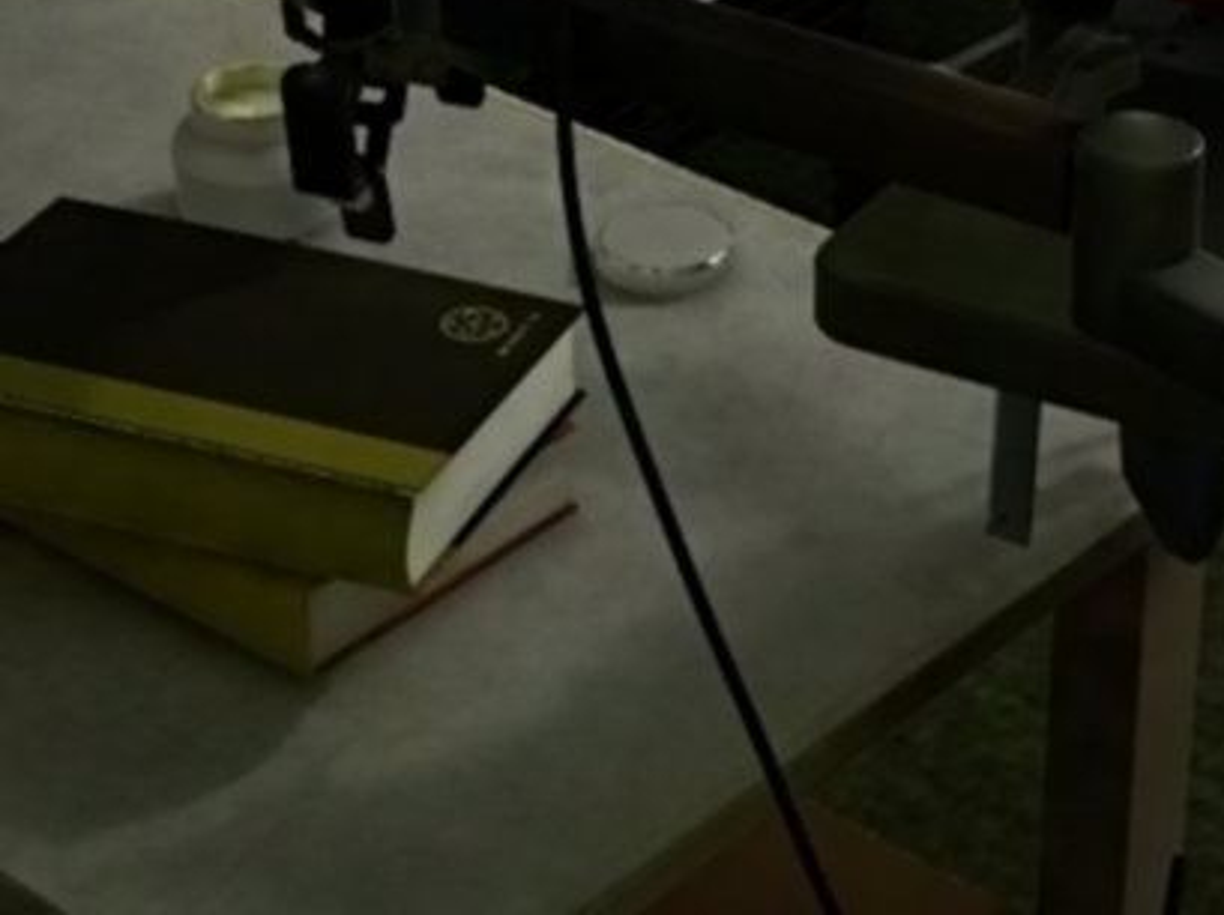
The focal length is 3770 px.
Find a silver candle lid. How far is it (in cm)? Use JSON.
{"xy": [623, 258], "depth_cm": 171.2}
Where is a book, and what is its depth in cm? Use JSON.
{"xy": [234, 414], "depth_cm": 144.1}
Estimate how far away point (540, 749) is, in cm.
140.2
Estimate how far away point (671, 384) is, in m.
1.640
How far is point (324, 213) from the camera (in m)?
1.748
